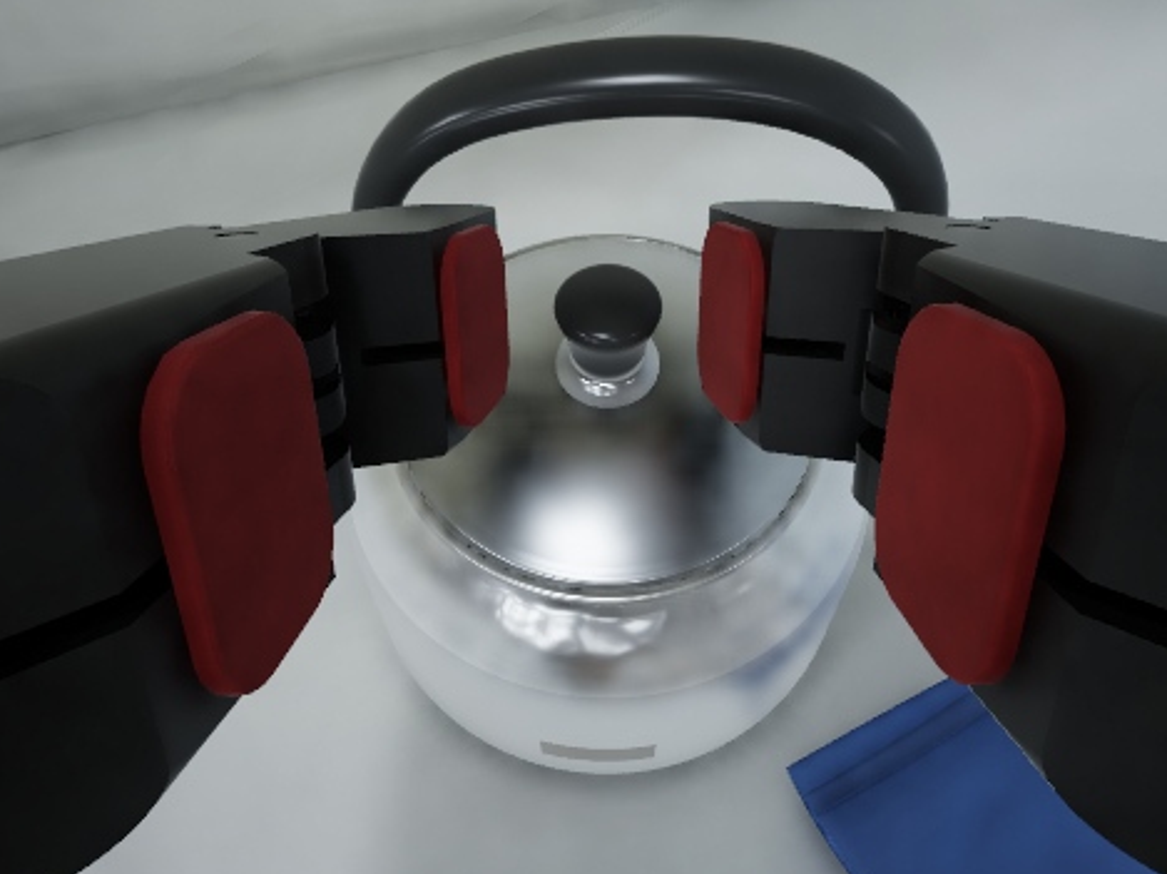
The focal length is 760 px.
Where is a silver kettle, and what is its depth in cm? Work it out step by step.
Pixel: (466, 621)
Edges: (383, 618), (833, 615)
Apparent size = sqrt((833 - 383)**2 + (618 - 615)**2) = 450 px
True size ~ 11.5 cm
Distance = focal length * true size / apparent size = 760 * 11.5 / 450 = 19.4 cm
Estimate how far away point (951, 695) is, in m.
0.25
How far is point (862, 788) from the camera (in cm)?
22.7
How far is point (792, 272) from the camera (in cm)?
12.0
